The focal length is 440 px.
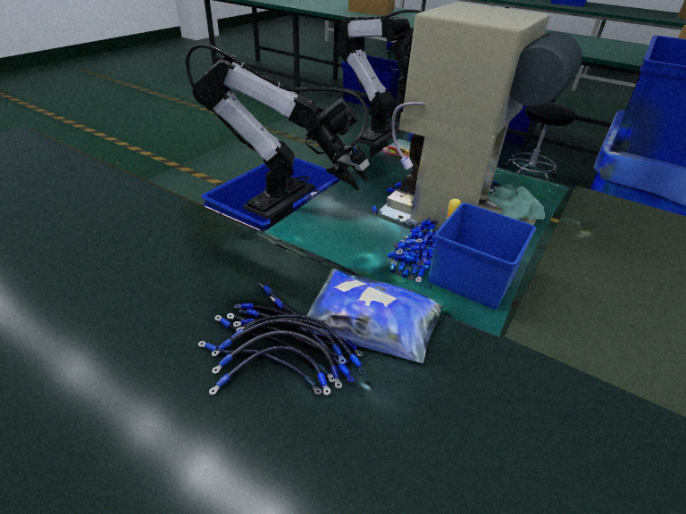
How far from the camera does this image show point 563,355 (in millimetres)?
900

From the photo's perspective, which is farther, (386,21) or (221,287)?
(386,21)

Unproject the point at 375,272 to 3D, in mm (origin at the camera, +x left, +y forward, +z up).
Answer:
(-79, 1061, -38)

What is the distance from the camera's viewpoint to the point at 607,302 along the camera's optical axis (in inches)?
40.77

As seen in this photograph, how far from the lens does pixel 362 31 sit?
1567 mm

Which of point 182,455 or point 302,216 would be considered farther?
point 302,216

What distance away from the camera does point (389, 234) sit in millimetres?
1192

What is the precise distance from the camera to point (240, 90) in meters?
1.102

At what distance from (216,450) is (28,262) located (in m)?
0.705

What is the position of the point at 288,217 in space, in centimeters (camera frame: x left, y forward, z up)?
(15.3, 123.6, 11.3)

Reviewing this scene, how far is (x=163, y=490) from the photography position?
0.645m

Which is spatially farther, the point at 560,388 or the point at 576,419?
the point at 560,388

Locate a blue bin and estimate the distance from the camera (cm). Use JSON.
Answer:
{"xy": [499, 245], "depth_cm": 107.6}

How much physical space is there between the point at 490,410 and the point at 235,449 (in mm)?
443

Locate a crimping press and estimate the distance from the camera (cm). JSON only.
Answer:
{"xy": [485, 70], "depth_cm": 92.6}

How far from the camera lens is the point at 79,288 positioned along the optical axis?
972mm

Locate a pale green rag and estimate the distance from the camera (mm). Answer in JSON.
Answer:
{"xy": [520, 209], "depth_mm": 1232}

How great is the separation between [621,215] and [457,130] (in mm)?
698

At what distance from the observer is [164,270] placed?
1032 millimetres

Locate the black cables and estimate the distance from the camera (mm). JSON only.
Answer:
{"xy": [333, 368], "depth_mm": 810}

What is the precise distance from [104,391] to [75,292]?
0.301 metres
